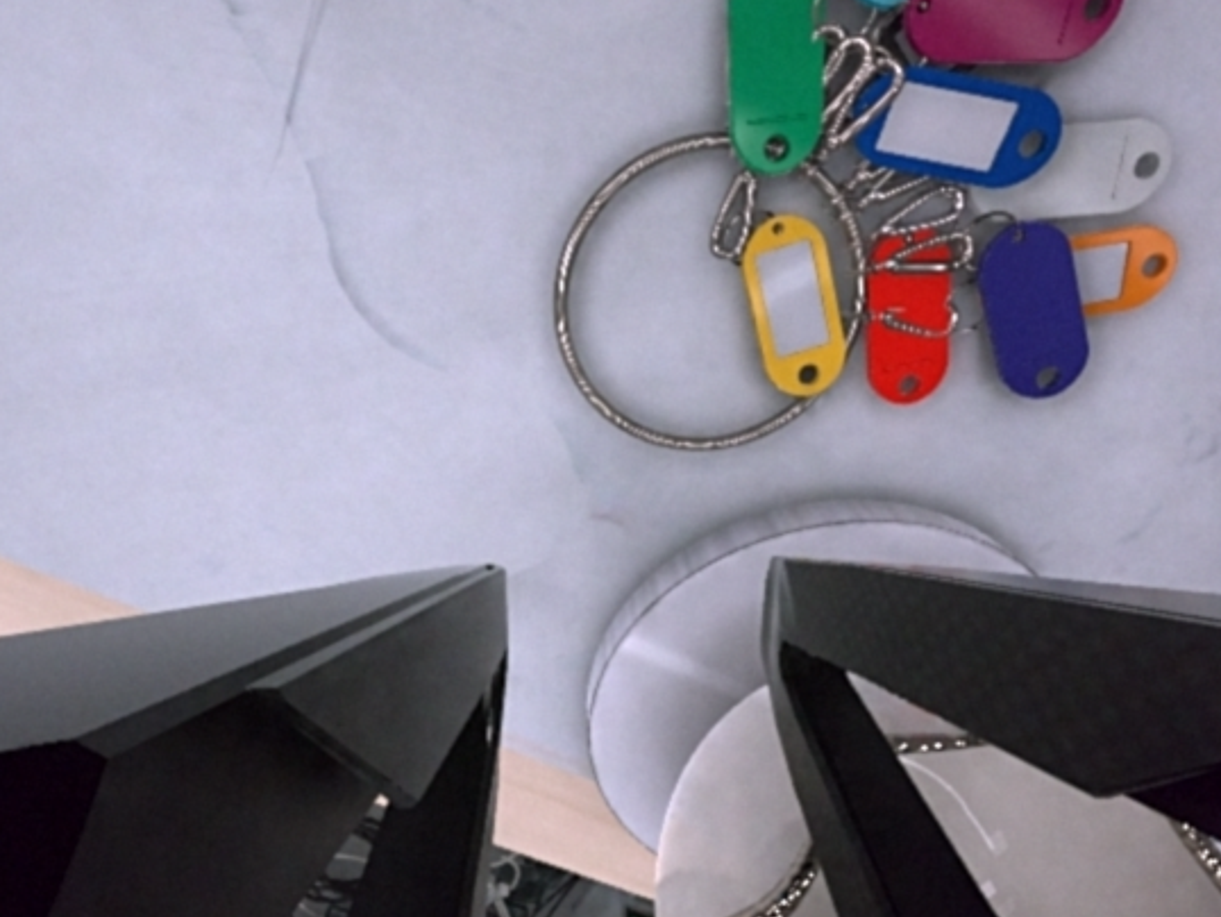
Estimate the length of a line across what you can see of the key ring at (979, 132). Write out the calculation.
Physical span ≈ 14.7 cm
Opposite edges: (579, 216), (1161, 180)
Apparent span = √((1161 - 579)² + (216 - 180)²) = 583 px
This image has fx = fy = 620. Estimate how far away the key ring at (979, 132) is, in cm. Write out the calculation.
Depth = focal length · physical span / apparent span = 620 · 14.7 / 583 = 15.6 cm
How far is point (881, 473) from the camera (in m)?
0.191
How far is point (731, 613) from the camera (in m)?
0.193
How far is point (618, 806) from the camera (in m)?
0.225
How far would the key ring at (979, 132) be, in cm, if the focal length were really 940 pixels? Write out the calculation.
Depth = focal length · physical span / apparent span = 940 · 14.7 / 583 = 23.7 cm
